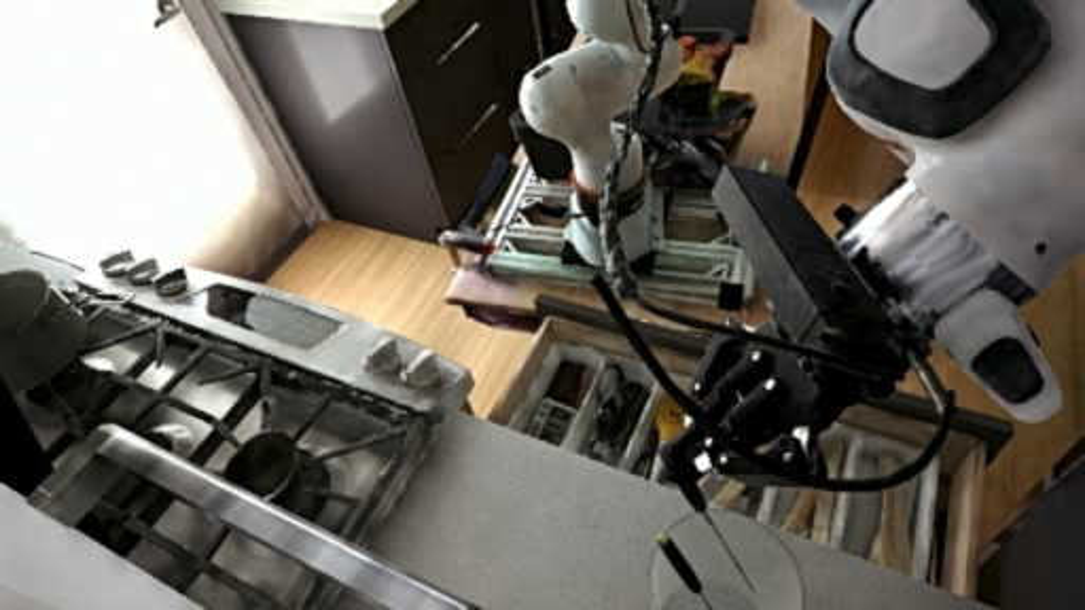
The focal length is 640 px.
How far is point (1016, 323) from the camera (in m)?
0.301
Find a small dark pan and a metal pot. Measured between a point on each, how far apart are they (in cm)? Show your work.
Small dark pan: at (276, 454), depth ~ 81.2 cm
Metal pot: at (32, 354), depth ~ 92.2 cm
Offset across the image ~ 41.2 cm
Depth offset = 92.2 - 81.2 = 11.0 cm
Distance = sqrt(offset across the image**2 + depth offset**2) = sqrt(41.2**2 + 11.0**2) = 42.6 cm
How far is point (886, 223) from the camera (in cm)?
32.5
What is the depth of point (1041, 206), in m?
0.286
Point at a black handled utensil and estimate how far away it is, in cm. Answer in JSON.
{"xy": [698, 500], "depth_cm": 45.7}
